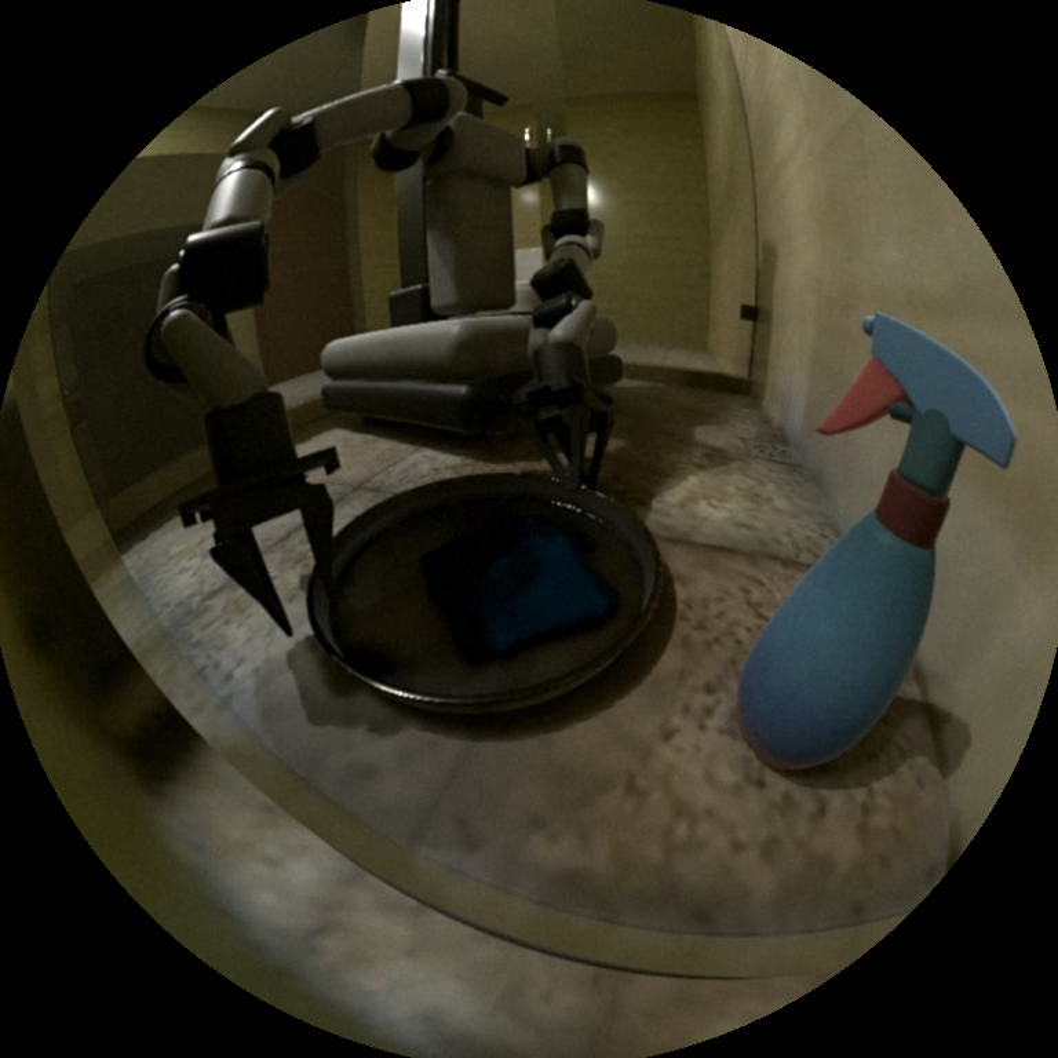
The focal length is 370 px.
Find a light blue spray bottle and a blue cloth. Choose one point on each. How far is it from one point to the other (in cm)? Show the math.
Light blue spray bottle: pixel (865, 583), depth ≈ 9.4 cm
Blue cloth: pixel (506, 579), depth ≈ 27.0 cm
Difference across the image ≈ 13.8 cm
Depth difference = 27.0 - 9.4 = 17.6 cm
Distance = sqrt(difference across the image^2 + depth difference^2) = sqrt(13.8^2 + 17.6^2) = 22.4 cm
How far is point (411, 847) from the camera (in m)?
0.120
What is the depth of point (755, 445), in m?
0.559
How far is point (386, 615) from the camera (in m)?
0.251
